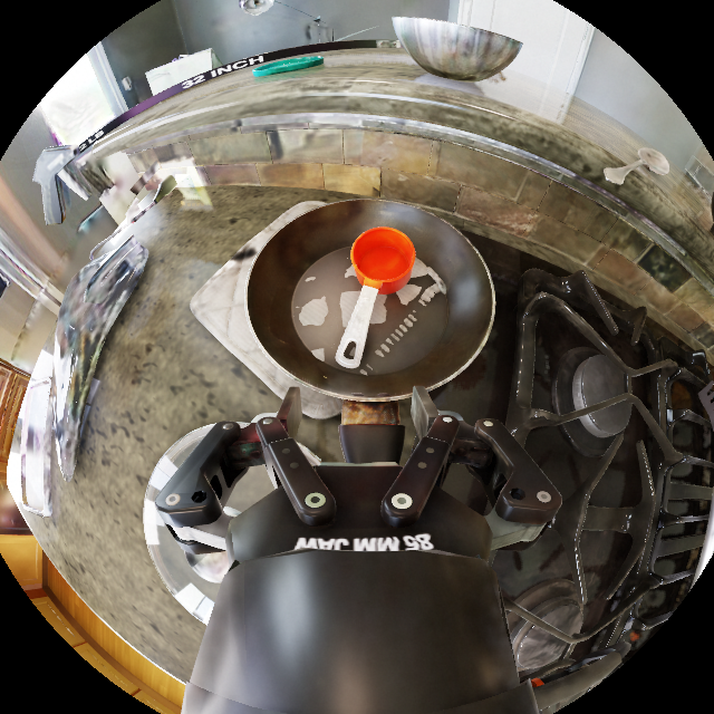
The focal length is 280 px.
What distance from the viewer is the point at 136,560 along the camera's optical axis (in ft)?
0.515

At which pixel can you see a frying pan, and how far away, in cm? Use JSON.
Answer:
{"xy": [465, 305], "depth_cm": 22.8}

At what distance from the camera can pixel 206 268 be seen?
28.1 centimetres

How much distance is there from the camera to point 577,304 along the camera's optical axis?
0.228m

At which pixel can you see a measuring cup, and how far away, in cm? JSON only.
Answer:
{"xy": [380, 268], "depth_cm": 24.8}

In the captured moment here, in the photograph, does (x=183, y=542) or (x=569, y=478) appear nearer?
(x=183, y=542)

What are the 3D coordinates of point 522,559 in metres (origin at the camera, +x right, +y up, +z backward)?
(0.137, -0.167, -0.160)

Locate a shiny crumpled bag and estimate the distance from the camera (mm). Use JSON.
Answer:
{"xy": [77, 328], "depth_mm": 228}

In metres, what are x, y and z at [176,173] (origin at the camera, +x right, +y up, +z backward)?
(-0.309, 0.315, -0.338)

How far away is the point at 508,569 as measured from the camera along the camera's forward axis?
0.158 metres

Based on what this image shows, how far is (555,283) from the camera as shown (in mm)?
228

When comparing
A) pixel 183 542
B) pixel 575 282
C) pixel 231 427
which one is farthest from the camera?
pixel 575 282

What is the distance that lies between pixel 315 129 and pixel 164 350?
0.972 ft

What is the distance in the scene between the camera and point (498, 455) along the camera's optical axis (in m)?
0.100

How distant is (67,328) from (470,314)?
0.483 m

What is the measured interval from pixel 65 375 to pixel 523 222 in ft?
1.924

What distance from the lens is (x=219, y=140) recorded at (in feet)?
0.894

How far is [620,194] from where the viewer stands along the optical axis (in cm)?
13.9

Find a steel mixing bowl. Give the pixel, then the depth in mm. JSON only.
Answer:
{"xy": [452, 60], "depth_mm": 129}

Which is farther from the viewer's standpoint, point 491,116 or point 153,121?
point 153,121

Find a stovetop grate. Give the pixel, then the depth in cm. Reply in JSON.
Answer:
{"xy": [573, 288], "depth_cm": 21.6}

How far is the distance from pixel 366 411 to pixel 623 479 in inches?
11.09
